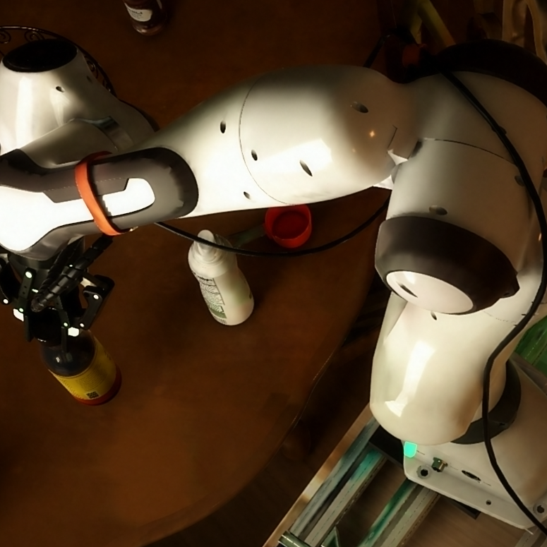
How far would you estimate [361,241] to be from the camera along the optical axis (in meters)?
2.10

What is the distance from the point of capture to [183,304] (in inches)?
82.84

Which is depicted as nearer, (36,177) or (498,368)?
(36,177)

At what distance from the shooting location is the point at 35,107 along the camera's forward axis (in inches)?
62.95

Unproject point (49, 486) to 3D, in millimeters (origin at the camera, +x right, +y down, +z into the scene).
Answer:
(-260, 248, 2047)

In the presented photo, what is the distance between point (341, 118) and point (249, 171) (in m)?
0.10

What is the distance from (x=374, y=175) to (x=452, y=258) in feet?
0.32

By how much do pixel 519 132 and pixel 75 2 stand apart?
1.06 metres

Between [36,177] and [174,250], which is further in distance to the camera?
[174,250]

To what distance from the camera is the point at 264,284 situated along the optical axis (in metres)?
2.10

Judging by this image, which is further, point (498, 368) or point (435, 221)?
point (498, 368)

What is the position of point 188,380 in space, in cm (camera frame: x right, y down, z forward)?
(-10.0, 12.5, 207.1)

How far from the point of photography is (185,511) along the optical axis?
2.02m

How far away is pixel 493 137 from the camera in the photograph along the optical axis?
132.1 cm

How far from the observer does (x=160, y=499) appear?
79.73 inches

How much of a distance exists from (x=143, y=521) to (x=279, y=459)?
2.647 feet

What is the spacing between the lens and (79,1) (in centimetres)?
226.6
